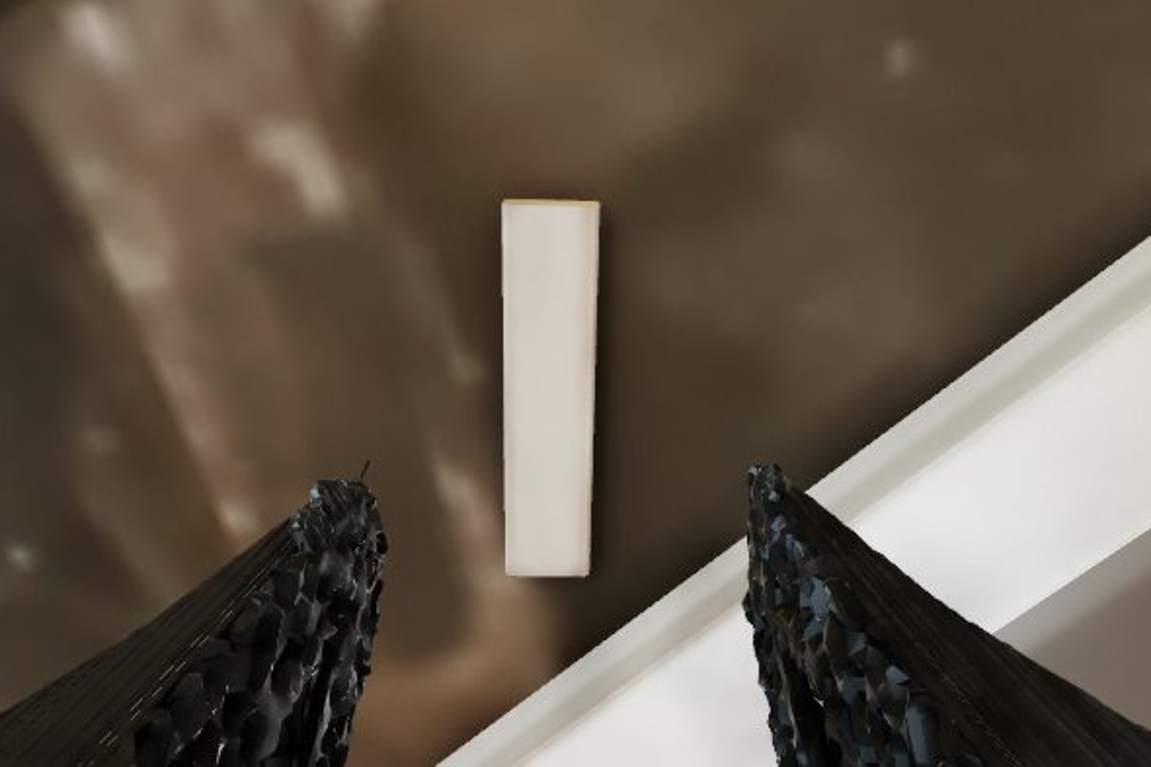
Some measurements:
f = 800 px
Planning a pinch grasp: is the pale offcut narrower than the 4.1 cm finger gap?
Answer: yes
